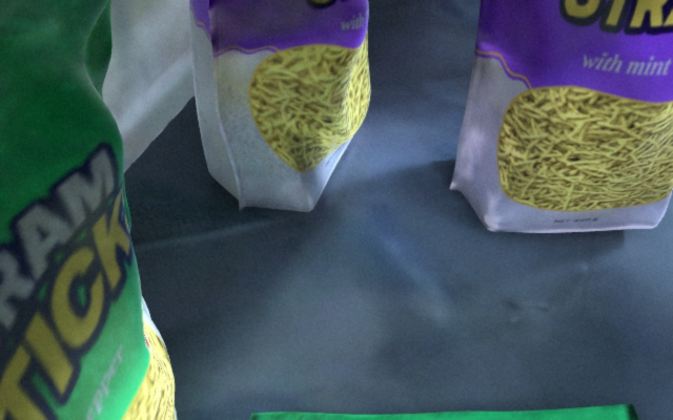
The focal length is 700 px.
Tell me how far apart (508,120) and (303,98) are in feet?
0.375

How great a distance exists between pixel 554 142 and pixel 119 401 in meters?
0.261

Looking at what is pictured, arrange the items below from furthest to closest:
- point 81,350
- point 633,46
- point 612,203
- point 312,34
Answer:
point 612,203, point 312,34, point 633,46, point 81,350

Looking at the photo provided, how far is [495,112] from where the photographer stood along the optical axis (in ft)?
1.301

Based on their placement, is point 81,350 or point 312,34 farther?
point 312,34

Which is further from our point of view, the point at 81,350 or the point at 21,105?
the point at 81,350

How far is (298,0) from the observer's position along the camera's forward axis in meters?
0.332

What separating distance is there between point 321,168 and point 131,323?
241 millimetres

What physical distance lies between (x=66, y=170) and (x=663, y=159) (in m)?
0.334

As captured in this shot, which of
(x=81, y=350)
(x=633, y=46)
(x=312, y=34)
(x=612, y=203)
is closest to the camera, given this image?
(x=81, y=350)

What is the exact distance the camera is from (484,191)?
0.443 metres

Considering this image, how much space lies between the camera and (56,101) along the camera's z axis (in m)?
0.171

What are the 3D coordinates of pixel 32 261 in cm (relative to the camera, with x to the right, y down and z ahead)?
(-7.7, 1.3, 17.8)

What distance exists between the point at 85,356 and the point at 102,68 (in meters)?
0.090

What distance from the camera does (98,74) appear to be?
0.224 m

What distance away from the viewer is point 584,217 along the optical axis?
436 millimetres

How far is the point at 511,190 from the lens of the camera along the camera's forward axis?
419mm

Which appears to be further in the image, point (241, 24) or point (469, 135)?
point (469, 135)

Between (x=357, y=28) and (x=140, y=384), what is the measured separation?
209mm

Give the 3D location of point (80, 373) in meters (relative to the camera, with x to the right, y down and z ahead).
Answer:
(-0.075, 0.048, 0.207)

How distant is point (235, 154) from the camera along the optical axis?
415 mm

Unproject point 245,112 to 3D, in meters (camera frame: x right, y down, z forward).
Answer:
(-0.050, -0.054, 0.389)

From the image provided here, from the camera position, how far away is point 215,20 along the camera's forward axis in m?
0.343
